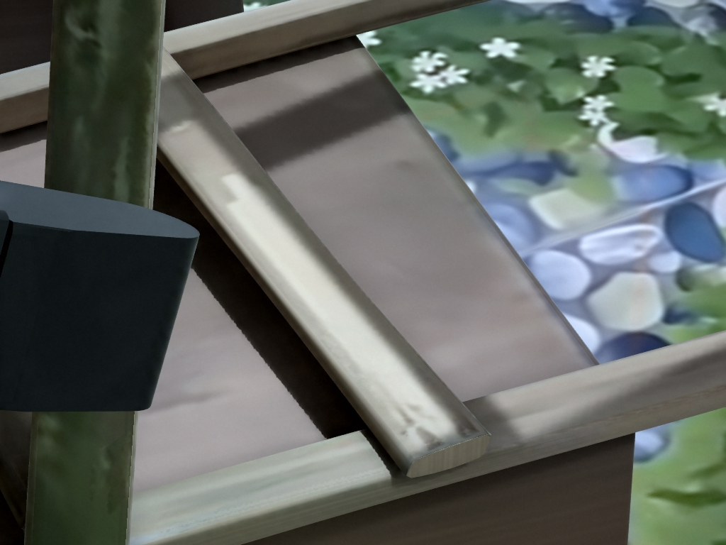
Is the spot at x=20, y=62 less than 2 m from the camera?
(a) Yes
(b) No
a
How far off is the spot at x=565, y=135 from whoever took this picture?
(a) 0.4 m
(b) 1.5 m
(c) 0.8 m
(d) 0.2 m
b
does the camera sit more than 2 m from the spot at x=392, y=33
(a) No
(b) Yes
a
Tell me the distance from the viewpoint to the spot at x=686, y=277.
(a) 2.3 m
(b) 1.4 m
b
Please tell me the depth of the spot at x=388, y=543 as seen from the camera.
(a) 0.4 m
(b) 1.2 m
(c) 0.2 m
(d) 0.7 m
d
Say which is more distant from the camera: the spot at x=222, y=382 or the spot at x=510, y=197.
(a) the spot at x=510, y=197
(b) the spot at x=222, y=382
a
